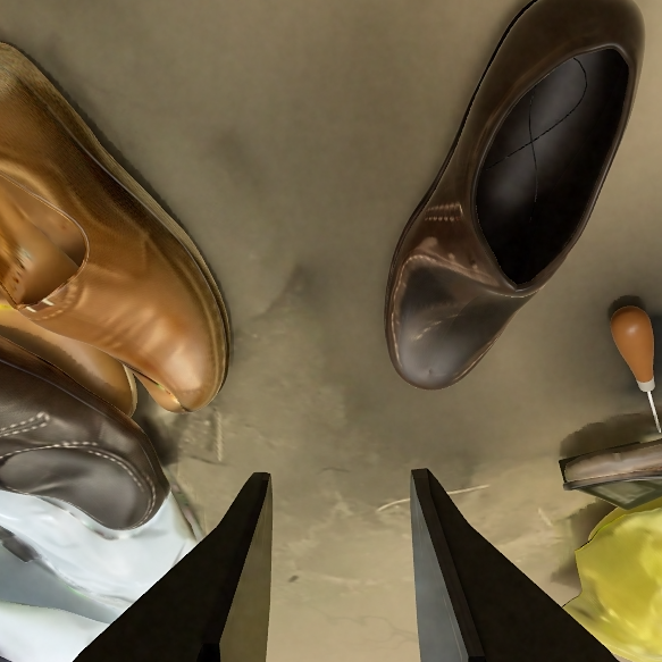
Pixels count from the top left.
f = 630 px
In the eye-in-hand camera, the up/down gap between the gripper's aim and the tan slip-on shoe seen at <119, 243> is 5 cm up.
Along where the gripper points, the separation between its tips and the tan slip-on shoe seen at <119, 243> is 24 cm.
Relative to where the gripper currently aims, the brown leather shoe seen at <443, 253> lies 6 cm right and 4 cm up.
